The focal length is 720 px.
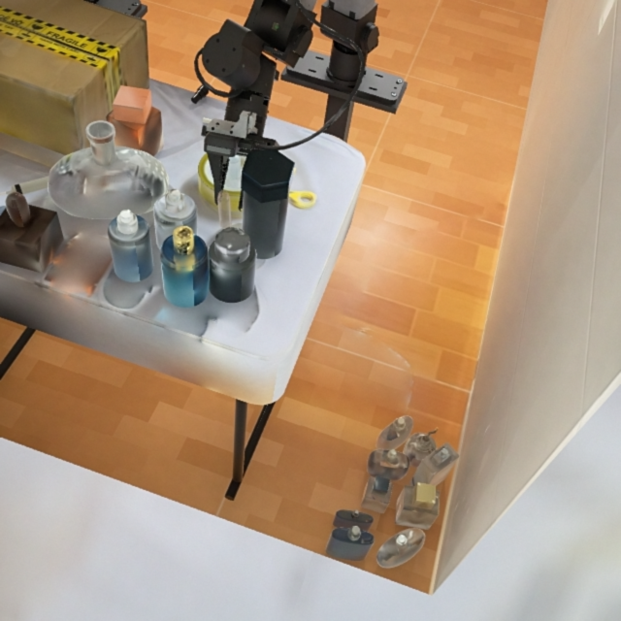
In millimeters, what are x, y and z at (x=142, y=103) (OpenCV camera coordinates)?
(-241, -297, 1034)

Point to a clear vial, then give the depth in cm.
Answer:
(224, 199), 97.8 cm

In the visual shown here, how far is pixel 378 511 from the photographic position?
1372mm

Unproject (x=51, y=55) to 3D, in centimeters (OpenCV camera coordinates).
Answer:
(-37.4, -36.8, 104.3)

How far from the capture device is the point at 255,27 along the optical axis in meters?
0.970

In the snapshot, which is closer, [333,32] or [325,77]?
[333,32]

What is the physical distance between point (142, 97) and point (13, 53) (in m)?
0.194

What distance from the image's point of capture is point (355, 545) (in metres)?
1.248

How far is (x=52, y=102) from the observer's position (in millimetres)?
1014

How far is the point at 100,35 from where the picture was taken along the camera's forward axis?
1.083 metres

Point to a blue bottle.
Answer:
(192, 274)

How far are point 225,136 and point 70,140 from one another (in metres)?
0.287

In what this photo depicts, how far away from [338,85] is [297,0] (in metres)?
0.309

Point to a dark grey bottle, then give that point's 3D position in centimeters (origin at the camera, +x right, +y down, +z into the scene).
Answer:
(260,233), at (-6.7, -10.4, 97.1)

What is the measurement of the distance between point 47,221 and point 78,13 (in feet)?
1.243

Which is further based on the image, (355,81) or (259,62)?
(355,81)

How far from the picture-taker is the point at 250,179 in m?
0.899

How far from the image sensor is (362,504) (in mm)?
1365

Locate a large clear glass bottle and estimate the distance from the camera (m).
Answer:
(117, 173), 0.972 m

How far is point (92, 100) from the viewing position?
41.25 inches

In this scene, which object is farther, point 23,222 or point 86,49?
point 86,49
